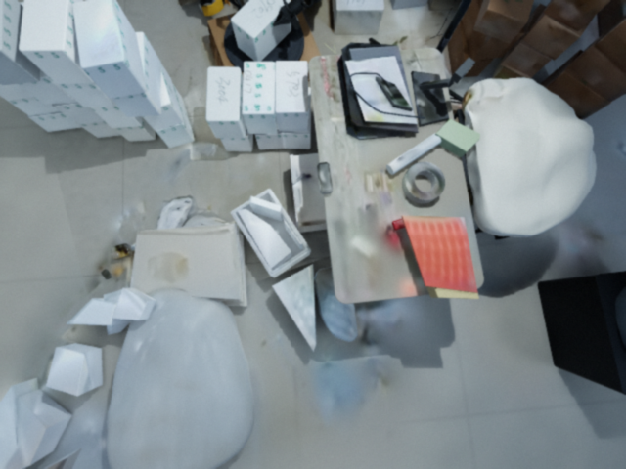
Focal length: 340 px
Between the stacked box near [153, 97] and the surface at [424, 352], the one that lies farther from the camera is the surface at [424, 352].
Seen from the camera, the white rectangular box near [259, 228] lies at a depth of 1.6 m.
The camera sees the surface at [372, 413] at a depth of 1.6 m.
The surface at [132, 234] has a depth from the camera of 1.7 m.
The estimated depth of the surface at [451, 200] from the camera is 1.3 m.
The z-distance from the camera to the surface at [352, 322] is 1.5 m.
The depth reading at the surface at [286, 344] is 1.6 m.
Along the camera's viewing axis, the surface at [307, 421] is 1.6 m out.
